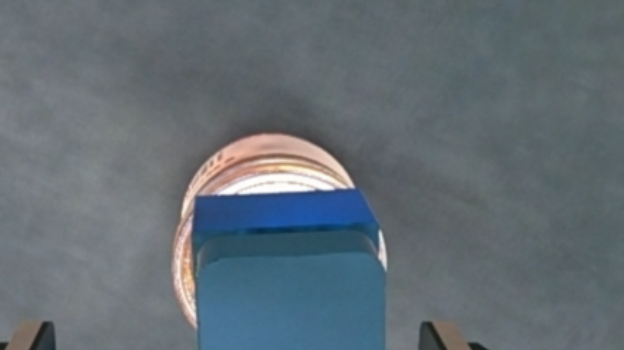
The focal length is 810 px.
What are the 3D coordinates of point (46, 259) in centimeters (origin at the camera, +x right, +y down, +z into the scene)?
(-12.5, 4.0, 37.0)

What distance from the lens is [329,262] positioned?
0.817 ft

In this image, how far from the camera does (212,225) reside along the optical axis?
0.27 m

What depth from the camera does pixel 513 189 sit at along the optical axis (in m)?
0.38

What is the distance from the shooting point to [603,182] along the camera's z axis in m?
0.39

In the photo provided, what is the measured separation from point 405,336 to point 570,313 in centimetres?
8.0

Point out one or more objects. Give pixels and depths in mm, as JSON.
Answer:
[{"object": "blue cube", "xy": [282, 313], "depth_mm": 252}]

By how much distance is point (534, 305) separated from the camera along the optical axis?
0.40 m

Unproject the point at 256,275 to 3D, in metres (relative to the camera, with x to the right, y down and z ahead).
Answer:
(-0.017, 0.031, 0.248)

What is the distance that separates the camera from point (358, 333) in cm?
25.7

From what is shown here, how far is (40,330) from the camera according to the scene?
17.4cm

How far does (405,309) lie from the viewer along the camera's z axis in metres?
0.40

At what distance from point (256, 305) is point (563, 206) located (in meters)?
0.19
